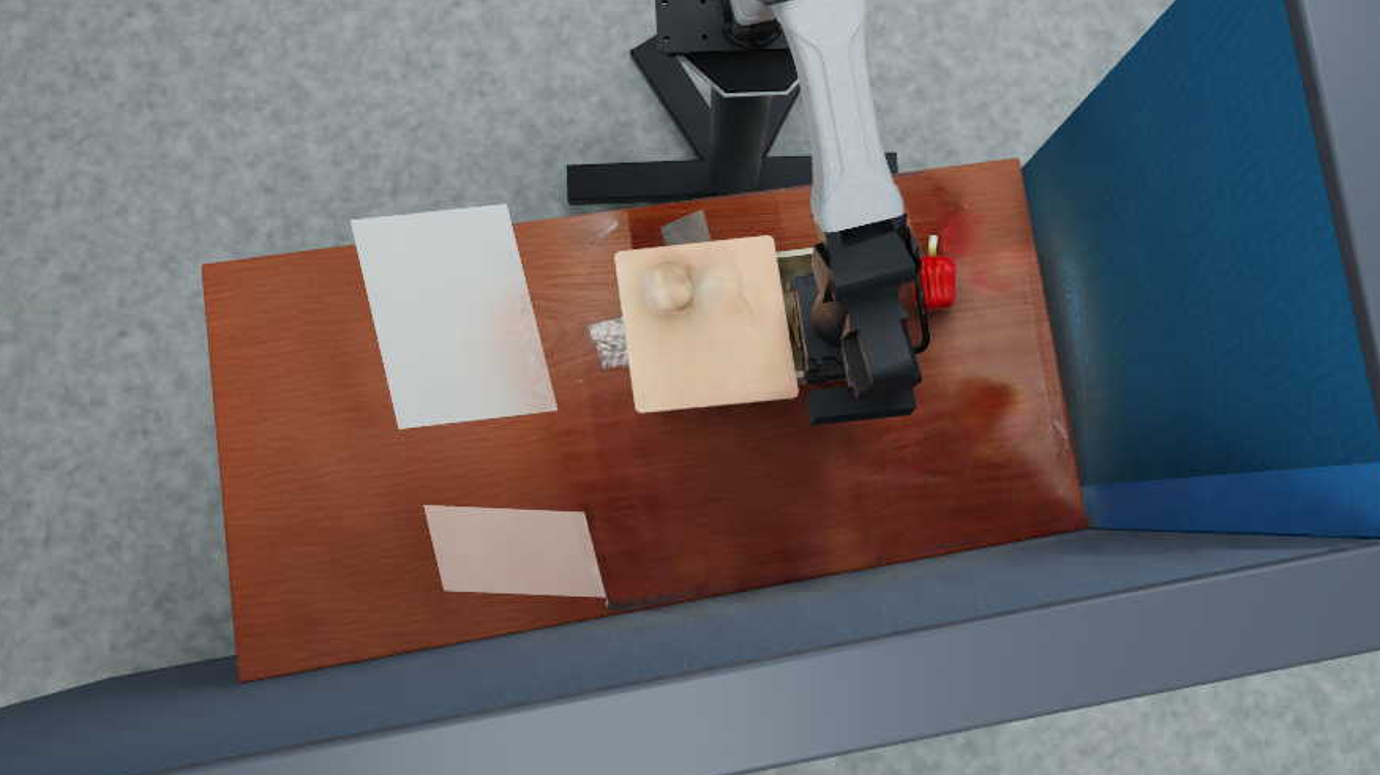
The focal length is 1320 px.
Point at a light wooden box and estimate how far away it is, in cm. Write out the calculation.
Pixel: (711, 355)
Edges: (696, 243), (716, 405)
Apparent size = √((716 − 696)² + (405 − 243)²) = 163 px
Real size ≈ 15.8 cm
Distance = focal length × real size ÷ apparent size = 1320 × 15.8 ÷ 163 = 128.0 cm
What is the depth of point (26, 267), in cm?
210.4
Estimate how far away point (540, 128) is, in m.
2.191
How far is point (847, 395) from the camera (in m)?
1.141
